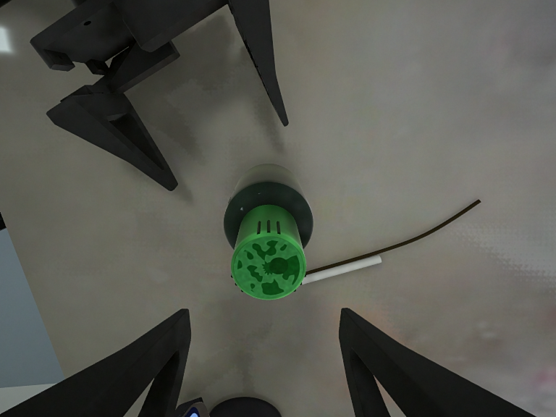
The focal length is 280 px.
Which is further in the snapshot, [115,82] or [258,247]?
[115,82]

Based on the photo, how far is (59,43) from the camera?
146 millimetres

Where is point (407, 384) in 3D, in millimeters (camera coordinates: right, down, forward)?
(28, 39, 62)

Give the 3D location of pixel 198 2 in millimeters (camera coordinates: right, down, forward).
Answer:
(-39, -101, 138)

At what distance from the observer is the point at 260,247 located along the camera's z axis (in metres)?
0.133

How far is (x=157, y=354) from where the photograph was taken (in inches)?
3.10

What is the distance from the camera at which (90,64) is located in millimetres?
185

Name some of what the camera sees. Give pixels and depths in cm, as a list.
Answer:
- white stick (353, 266): 28.1 cm
- green cap (267, 243): 13.2 cm
- long dark brown rod (431, 231): 27.7 cm

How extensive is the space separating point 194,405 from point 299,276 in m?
0.263

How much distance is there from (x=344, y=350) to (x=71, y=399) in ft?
0.276

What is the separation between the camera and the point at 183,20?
14.3 cm

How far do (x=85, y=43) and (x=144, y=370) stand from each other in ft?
0.585

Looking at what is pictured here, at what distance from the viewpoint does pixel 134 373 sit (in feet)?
0.218

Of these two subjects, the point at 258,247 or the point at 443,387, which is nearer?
the point at 443,387

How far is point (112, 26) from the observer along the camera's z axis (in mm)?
159

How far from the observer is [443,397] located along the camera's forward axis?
54mm

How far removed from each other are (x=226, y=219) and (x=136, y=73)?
0.115 metres

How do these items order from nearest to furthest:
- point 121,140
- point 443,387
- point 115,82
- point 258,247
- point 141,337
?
point 443,387 < point 141,337 < point 258,247 < point 121,140 < point 115,82
